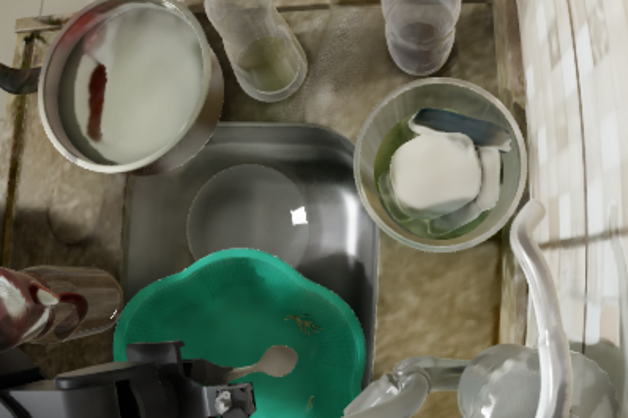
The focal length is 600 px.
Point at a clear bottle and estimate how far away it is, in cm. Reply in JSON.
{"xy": [243, 33], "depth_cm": 46.3}
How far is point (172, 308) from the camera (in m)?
0.662
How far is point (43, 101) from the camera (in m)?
0.586
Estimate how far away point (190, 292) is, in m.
0.642
